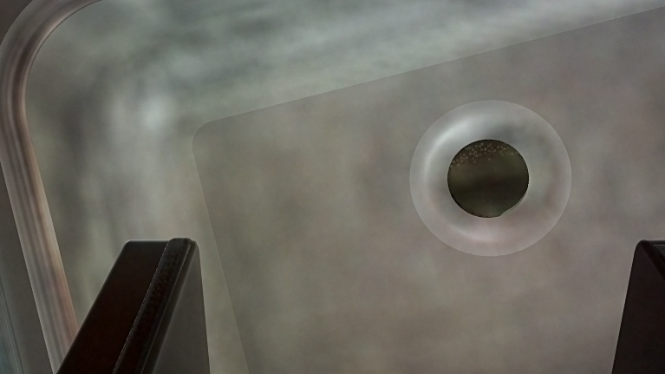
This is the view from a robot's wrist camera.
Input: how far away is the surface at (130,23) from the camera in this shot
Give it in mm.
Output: 374 mm
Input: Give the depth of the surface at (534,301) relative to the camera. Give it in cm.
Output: 43.9 cm
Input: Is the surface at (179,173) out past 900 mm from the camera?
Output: no
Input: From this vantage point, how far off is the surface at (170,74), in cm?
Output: 43.0 cm
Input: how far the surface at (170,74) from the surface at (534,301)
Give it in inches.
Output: 9.4 in
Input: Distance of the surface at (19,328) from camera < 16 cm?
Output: no
